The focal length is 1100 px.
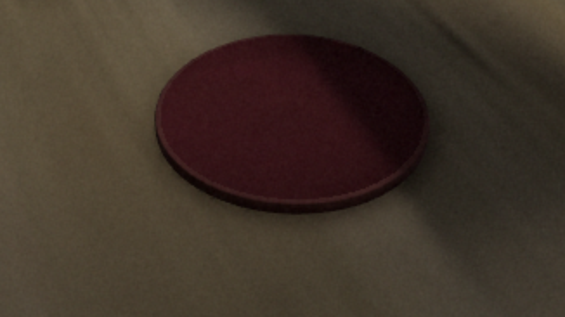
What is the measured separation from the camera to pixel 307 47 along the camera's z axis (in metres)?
0.400

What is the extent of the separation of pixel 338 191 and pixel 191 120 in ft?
0.193

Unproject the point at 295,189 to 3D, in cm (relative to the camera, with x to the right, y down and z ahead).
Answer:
(0.4, 1.0, 34.1)

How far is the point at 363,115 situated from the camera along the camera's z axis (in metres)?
0.370

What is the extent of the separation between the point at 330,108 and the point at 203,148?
4.7 cm

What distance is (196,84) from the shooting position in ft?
1.253

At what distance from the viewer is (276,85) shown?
38.2cm

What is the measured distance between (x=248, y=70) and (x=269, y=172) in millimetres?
55

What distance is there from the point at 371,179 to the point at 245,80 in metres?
0.066

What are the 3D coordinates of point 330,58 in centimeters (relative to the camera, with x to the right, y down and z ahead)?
(1.7, -3.6, 39.5)

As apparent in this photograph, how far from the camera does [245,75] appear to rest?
386 millimetres

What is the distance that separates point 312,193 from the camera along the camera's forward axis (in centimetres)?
34.0

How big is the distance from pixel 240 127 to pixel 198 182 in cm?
2.9

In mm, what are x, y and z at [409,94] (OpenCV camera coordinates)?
(44, -22, 379)

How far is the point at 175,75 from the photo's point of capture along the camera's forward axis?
38.6 cm

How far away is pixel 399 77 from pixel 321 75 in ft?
0.090

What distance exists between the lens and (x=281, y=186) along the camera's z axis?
0.342m

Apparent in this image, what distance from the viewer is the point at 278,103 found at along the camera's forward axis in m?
0.374
